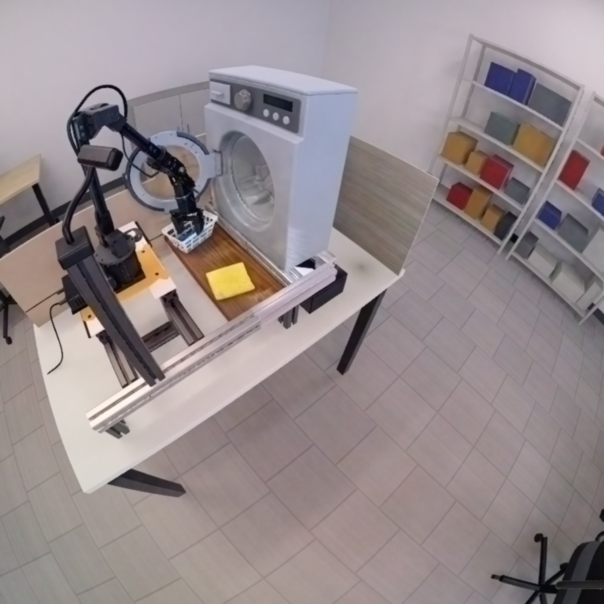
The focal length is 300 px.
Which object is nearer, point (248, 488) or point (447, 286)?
point (248, 488)

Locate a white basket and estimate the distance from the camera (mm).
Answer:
[207,235], 860 mm

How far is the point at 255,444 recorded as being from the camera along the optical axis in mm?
1299

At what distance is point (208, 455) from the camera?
1237 mm

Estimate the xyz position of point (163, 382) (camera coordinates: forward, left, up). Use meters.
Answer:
(0.545, 0.278, -0.162)

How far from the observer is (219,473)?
1.19 m

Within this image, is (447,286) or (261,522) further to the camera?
(447,286)

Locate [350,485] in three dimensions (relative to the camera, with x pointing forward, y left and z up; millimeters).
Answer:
(1205, -225, -856)

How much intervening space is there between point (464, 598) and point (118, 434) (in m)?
1.69

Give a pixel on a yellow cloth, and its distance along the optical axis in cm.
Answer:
(236,275), 77.7 cm

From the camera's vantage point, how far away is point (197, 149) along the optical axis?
2.258ft

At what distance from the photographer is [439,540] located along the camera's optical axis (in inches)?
40.03

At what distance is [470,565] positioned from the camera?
91.0 cm

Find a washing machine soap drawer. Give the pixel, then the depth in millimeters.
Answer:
(221, 93), 570 millimeters

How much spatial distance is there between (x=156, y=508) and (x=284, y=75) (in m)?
1.66

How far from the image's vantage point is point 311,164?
55.4 cm

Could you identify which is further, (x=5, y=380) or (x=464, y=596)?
(x=5, y=380)

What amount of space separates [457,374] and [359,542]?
3.624 ft

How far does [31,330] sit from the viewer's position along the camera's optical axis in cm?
149.1

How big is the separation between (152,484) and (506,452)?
177.5 centimetres
